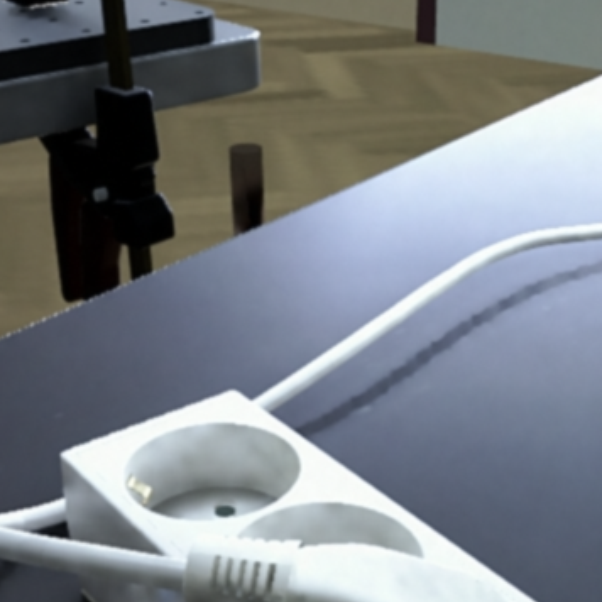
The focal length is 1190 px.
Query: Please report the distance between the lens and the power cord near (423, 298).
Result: approx. 39.4 centimetres
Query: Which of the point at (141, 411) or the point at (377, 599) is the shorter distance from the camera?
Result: the point at (377, 599)
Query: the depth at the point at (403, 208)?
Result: approx. 52.2 centimetres
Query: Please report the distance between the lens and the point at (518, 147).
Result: approx. 59.6 centimetres
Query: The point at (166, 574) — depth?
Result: approx. 20.4 centimetres
